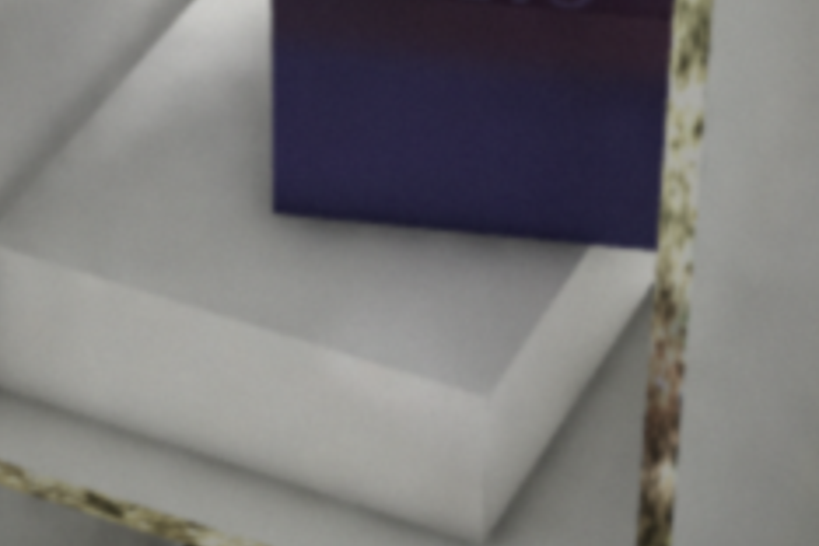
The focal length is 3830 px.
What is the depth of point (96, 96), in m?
1.533
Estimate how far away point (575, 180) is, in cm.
142.4
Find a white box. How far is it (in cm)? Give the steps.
Position in the image: (355, 341)
Edges: (79, 133), (528, 471)
Apparent size = √((528 - 79)² + (471 - 133)²) = 562 px
True size ≈ 22.3 cm
Distance = focal length · true size / apparent size = 3830 · 22.3 / 562 = 152.0 cm
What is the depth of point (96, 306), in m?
1.438
